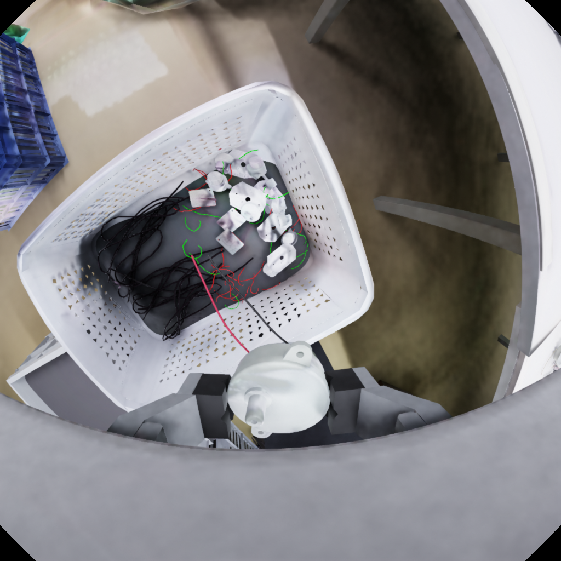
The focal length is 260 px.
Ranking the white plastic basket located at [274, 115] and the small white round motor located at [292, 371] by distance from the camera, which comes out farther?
white plastic basket
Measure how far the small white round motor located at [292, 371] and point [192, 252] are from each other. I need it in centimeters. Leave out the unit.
44.8
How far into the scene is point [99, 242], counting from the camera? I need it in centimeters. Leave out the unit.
46.7
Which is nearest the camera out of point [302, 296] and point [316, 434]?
point [316, 434]
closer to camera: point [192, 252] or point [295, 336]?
point [295, 336]
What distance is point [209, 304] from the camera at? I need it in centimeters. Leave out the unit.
53.3
